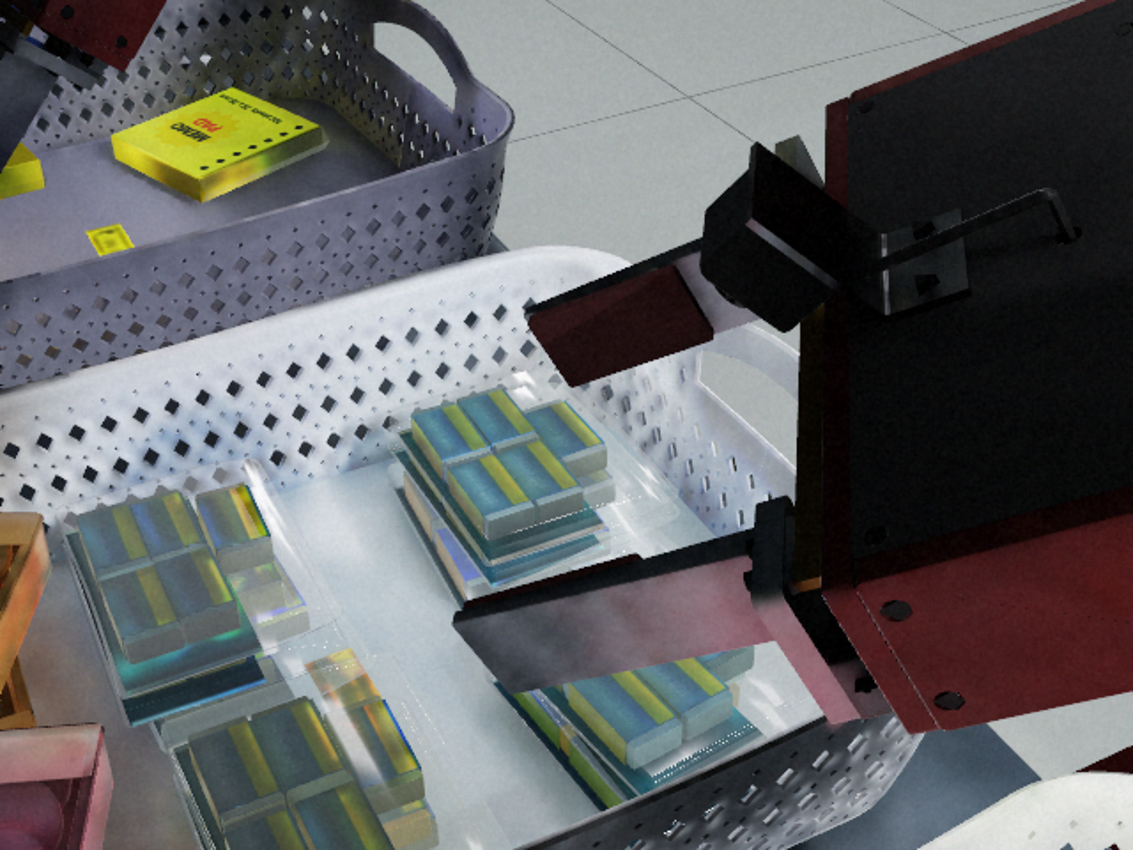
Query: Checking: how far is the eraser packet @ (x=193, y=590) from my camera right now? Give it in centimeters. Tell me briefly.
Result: Roughly 51.8 centimeters.
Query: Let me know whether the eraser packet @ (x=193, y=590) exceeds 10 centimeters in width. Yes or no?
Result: no
